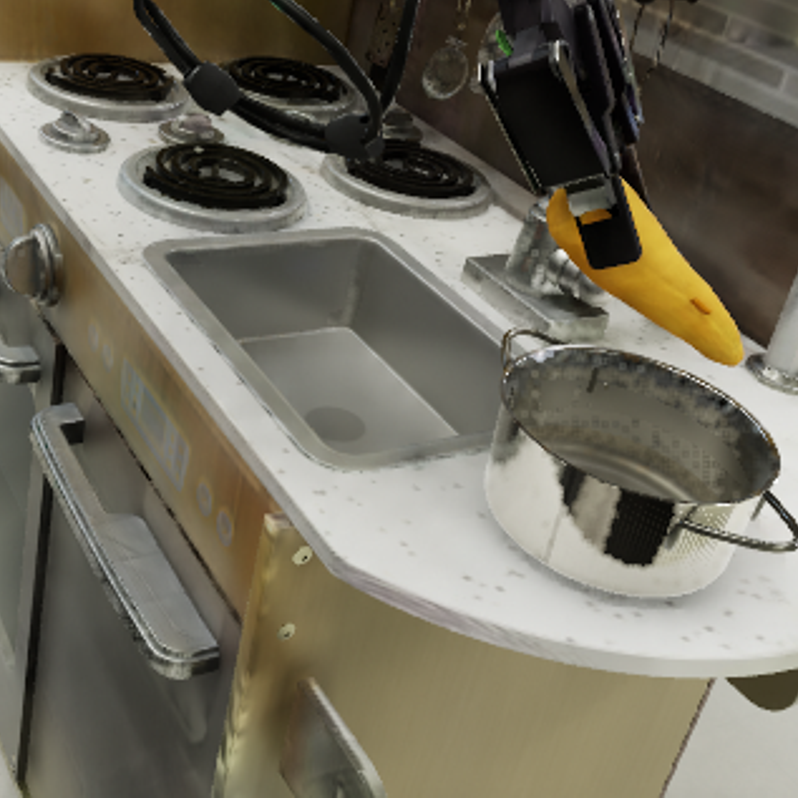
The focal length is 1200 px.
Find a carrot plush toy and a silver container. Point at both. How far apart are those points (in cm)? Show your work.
Carrot plush toy: pixel (665, 275), depth ≈ 50.5 cm
Silver container: pixel (620, 497), depth ≈ 50.1 cm
Difference in the image plane ≈ 9.4 cm
Depth difference = 50.5 − 50.1 = 0.4 cm
Straight-line distance = √(difference in the image plane² + depth difference²) = √(9.4² + 0.4²) = 9.4 cm
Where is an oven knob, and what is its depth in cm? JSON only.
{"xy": [18, 255], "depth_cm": 81.3}
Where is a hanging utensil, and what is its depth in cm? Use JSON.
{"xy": [451, 76], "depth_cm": 95.8}
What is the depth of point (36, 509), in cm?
90.2
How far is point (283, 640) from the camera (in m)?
0.594
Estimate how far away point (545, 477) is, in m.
0.520
